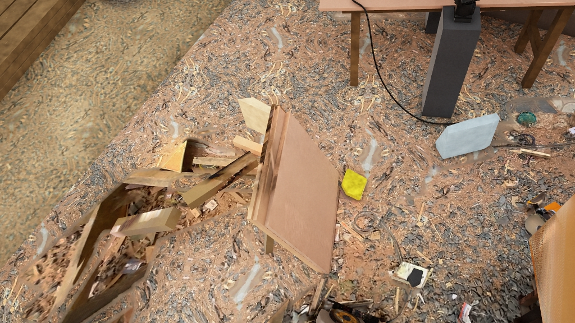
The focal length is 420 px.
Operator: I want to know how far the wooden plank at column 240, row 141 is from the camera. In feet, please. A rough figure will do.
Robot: 7 ft
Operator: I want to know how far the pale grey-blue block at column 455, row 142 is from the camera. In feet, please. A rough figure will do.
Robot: 6 ft
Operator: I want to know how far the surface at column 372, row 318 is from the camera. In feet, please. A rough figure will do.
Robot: 5 ft
